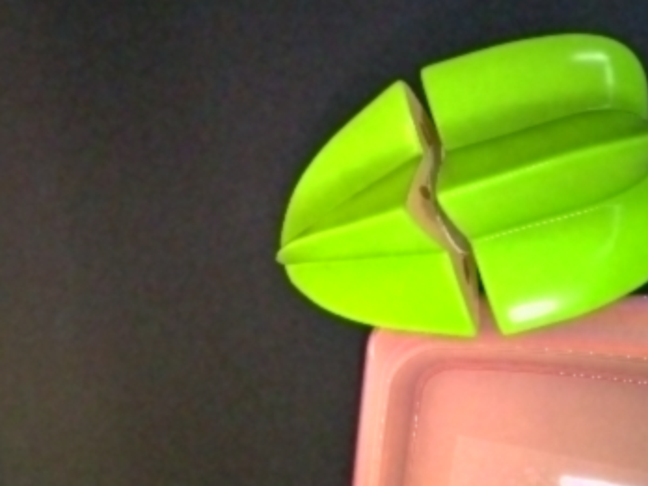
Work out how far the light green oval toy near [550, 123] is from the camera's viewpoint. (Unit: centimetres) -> 7.6 cm.
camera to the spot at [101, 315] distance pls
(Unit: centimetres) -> 16.0 cm.
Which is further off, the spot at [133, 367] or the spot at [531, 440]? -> The spot at [133, 367].
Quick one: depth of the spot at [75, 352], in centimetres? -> 16.7 cm.
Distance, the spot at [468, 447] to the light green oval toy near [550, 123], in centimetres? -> 8.2 cm.
